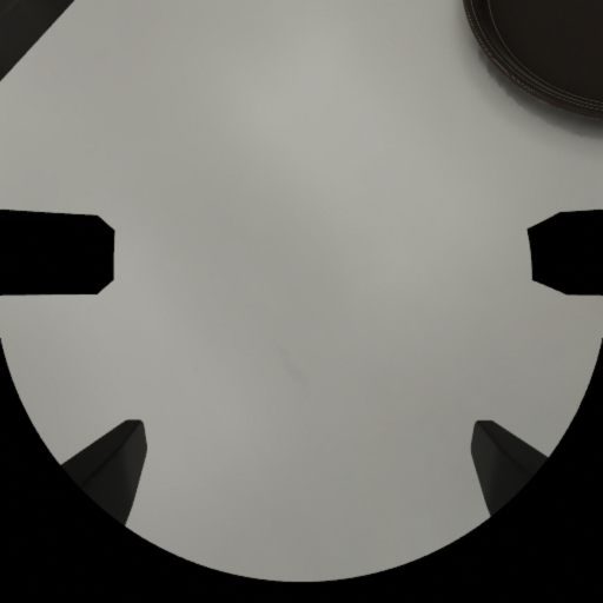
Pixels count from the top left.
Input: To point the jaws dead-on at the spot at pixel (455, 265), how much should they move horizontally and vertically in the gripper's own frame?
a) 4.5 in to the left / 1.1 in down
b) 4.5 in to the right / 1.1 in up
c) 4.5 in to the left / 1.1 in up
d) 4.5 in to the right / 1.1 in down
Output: d
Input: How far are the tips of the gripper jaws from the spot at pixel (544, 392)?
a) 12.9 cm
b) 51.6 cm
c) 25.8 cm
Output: c
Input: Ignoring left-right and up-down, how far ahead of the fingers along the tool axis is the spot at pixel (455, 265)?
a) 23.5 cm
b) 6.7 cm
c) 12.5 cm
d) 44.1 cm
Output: a
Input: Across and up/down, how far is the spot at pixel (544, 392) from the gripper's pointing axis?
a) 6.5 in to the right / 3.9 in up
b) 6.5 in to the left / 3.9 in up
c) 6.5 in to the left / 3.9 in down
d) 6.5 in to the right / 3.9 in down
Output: d
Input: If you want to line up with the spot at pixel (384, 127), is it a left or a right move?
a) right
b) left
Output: a
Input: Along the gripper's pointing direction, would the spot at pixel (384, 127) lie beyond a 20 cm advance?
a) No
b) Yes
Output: b
